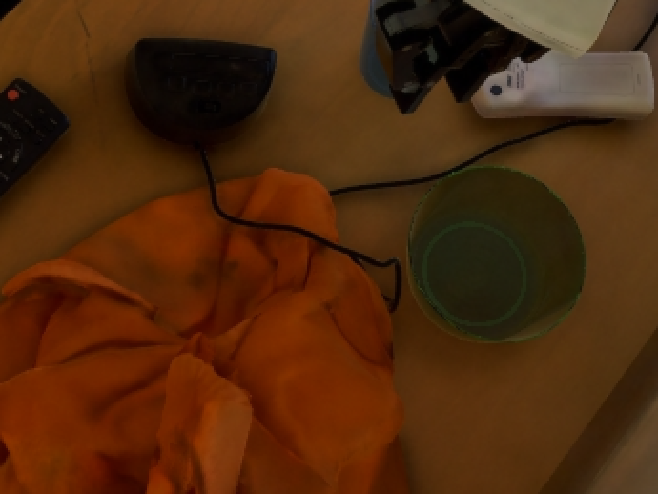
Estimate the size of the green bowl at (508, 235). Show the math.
Physical size ~ 11.8 cm
Edge pixels: (406, 254), (585, 254)
Apparent size = 585 - 406 = 179 px
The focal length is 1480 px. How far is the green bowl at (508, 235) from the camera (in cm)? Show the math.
Depth = focal length * physical size / apparent size = 1480 * 11.8 / 179 = 97.6 cm
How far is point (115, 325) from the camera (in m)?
0.900
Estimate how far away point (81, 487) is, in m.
0.837
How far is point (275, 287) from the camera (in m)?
0.929
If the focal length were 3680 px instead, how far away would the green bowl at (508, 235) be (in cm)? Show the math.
Depth = focal length * physical size / apparent size = 3680 * 11.8 / 179 = 242.6 cm
